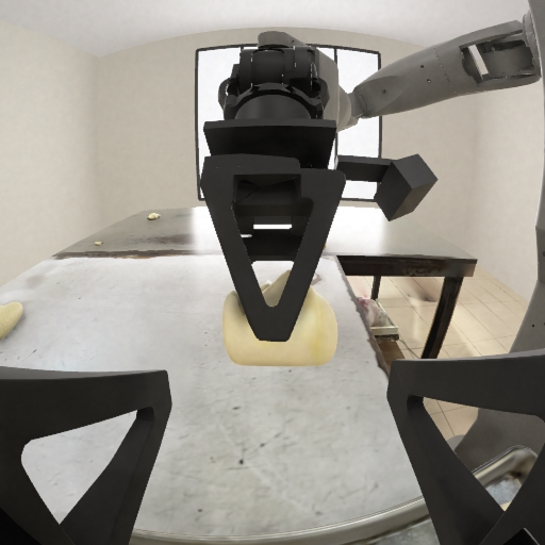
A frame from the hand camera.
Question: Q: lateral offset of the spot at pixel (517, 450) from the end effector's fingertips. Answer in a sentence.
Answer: The lateral offset of the spot at pixel (517, 450) from the gripper fingertips is 24.2 cm to the right.

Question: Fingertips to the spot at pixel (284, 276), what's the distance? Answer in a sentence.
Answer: Measured from the fingertips, the spot at pixel (284, 276) is 5.8 cm away.

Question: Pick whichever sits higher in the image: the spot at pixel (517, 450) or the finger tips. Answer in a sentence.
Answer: The finger tips are higher in the image.

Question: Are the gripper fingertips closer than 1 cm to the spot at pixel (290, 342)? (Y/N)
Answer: N

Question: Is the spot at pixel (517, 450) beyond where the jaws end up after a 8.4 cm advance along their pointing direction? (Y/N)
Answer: N

